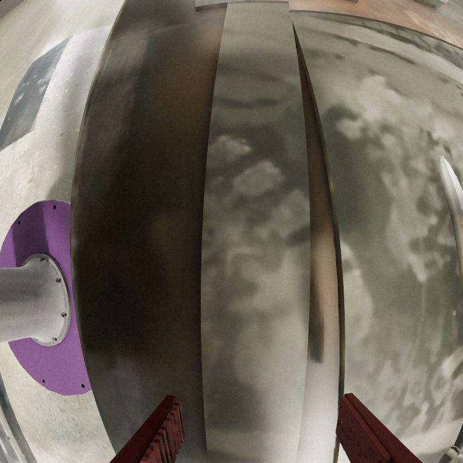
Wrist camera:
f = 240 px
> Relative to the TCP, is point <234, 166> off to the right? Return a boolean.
False
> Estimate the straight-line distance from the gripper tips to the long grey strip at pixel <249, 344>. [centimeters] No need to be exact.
4
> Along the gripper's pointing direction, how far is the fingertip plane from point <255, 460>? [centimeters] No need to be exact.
2
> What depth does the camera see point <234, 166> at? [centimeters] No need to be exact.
12
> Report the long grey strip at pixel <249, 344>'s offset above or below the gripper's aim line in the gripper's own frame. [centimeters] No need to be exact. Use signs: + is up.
3
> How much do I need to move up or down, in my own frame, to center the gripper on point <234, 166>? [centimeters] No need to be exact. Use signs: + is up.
12
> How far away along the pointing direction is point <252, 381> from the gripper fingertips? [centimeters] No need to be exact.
2
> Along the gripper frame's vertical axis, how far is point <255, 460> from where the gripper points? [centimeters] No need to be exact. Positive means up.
-5
